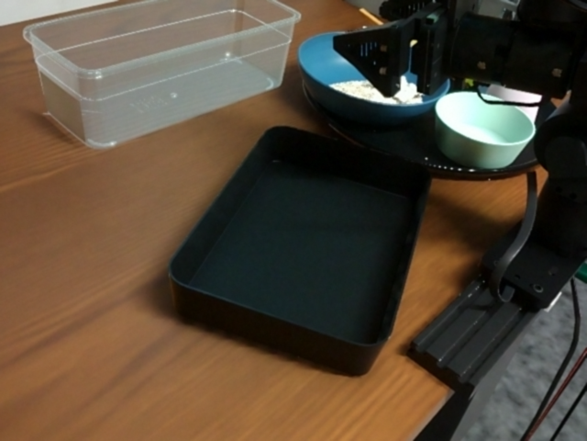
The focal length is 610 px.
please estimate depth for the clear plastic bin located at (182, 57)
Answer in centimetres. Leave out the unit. 67.7
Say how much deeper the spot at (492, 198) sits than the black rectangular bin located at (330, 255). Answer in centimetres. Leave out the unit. 11.3
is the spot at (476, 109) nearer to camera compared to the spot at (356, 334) No
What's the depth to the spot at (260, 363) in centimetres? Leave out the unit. 48.5
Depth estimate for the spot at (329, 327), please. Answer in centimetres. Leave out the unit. 51.8
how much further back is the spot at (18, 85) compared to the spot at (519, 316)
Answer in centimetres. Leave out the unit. 21.7
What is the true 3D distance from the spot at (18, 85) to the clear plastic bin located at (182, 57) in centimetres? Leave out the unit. 23.4
